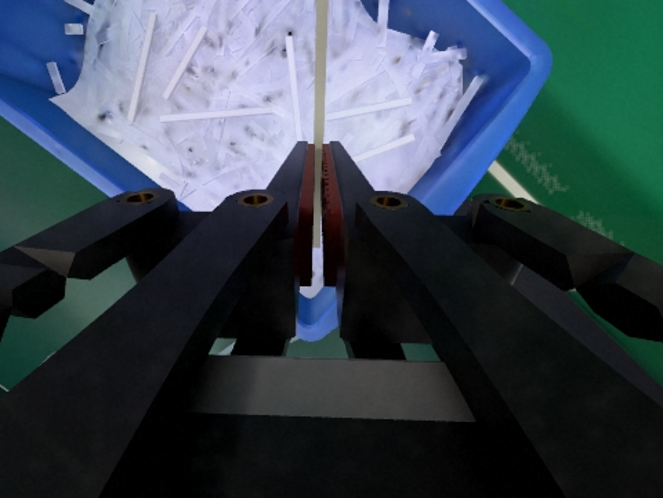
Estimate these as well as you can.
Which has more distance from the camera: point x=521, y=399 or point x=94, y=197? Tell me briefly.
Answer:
Depth comparison of point x=94, y=197 and point x=521, y=399: the farther is point x=94, y=197.
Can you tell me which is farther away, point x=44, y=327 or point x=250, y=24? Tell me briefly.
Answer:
As for point x=44, y=327 and point x=250, y=24, the farther away is point x=44, y=327.
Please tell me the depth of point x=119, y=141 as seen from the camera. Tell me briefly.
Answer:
Relative to the camera, point x=119, y=141 sits at a depth of 0.151 m.
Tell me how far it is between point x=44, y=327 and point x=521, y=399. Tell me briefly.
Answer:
Taking depth into account, point x=44, y=327 and point x=521, y=399 are 0.336 m apart.
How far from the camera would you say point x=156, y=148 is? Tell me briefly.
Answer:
Seen from the camera, point x=156, y=148 lies at a depth of 0.151 m.
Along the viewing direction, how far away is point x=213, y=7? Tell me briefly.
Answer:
The z-distance from the camera to point x=213, y=7 is 0.144 m.
